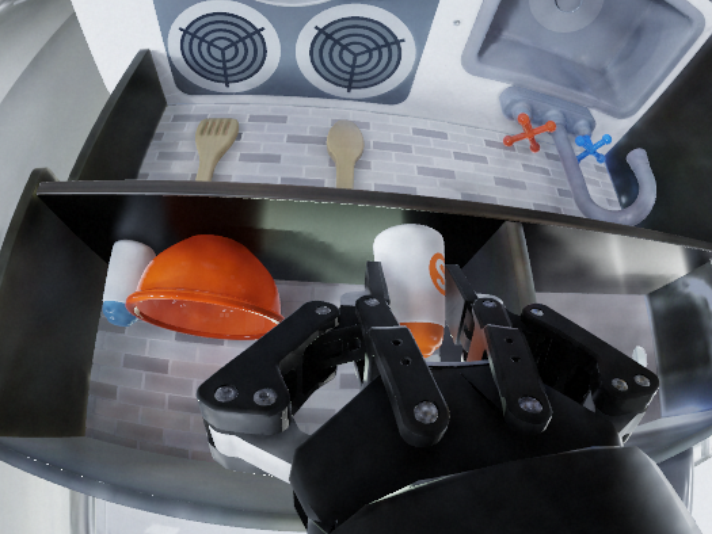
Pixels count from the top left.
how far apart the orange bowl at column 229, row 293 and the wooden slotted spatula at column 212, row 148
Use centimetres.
approx. 20.8 cm
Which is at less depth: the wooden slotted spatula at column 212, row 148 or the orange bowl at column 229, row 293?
the orange bowl
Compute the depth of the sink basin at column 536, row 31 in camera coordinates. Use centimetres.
approx. 33.0 cm
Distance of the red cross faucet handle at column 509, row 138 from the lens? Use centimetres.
approx. 33.9 cm
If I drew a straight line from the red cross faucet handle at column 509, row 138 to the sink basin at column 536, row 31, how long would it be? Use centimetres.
approx. 15.3 cm
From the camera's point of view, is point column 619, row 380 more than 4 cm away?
yes
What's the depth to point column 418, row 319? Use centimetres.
approx. 15.0 cm
